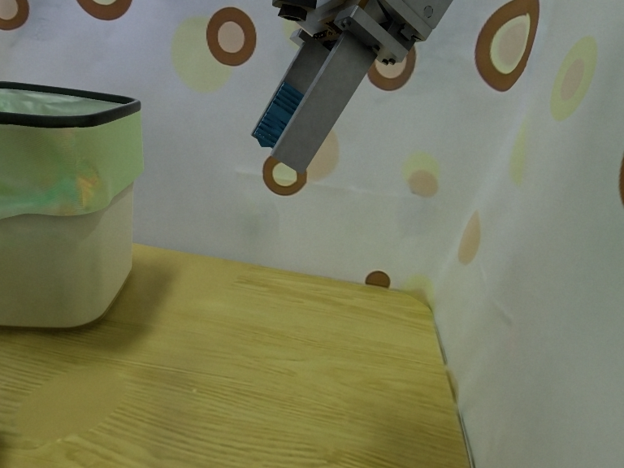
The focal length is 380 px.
**Question:** What's the depth to the green trash bag liner at 30,183?
**Answer:** about 15.1 inches

**Question:** Estimate the true distance between the spot at 6,376 and the green trash bag liner at 30,183.
**Answer:** about 8.4 inches

**Question:** Between the spot at 41,226 and the spot at 240,422, what's the distance?
**Answer:** about 11.8 inches

